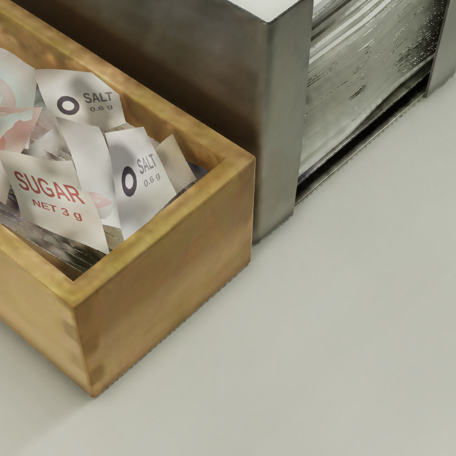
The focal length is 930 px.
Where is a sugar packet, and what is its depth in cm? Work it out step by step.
Pixel: (36, 184)
Endpoints: (20, 214), (82, 191)
Span in the image = √((82 − 20)² + (214 − 191)²) = 66 px
Real span ≈ 2.3 cm
Distance = focal length × real span / span in the image = 930 × 2.3 / 66 = 32.4 cm
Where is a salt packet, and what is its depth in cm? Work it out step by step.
Pixel: (134, 194)
Endpoints: (114, 186), (168, 177)
Span in the image = √((168 − 114)² + (186 − 177)²) = 55 px
Real span ≈ 1.9 cm
Distance = focal length × real span / span in the image = 930 × 1.9 / 55 = 32.1 cm
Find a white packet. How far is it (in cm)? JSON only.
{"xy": [5, 76], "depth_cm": 36.5}
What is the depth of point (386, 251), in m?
0.38
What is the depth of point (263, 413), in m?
0.34
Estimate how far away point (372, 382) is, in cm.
34.4
